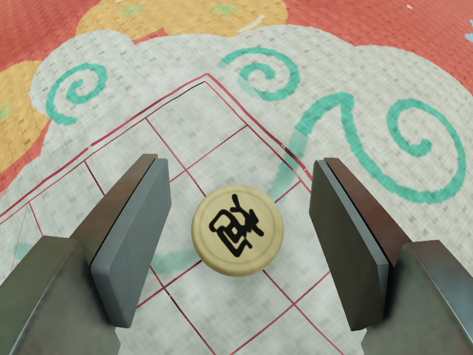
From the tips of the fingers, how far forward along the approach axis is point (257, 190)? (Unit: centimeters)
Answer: I'd say 1.1 centimeters.
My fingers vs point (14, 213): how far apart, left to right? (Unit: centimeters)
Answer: Just about 9.2 centimeters left.
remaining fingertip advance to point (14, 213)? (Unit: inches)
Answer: About 0.5 inches.
